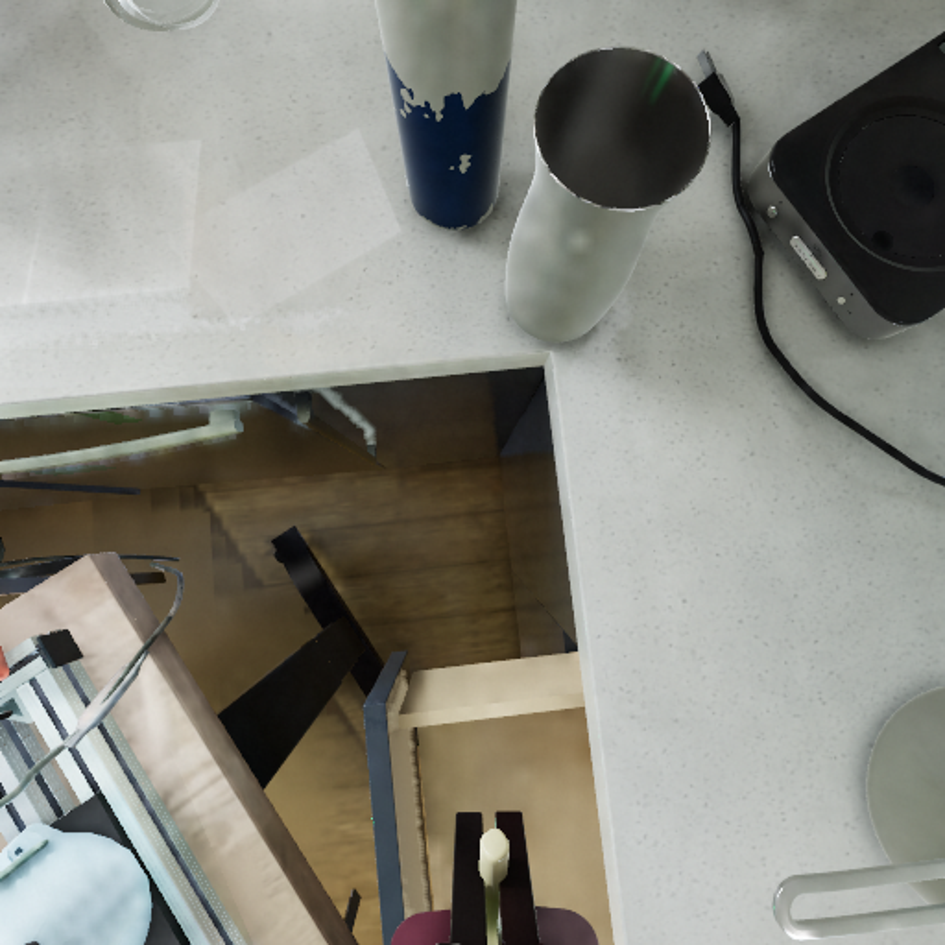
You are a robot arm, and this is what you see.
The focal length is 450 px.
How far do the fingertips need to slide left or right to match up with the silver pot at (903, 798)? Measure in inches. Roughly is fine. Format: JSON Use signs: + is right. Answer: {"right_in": 11}
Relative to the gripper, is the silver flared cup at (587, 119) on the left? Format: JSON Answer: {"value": false}
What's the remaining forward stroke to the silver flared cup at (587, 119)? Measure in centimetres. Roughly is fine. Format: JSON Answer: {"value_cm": 10}
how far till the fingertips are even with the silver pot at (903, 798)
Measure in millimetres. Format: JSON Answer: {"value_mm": 177}
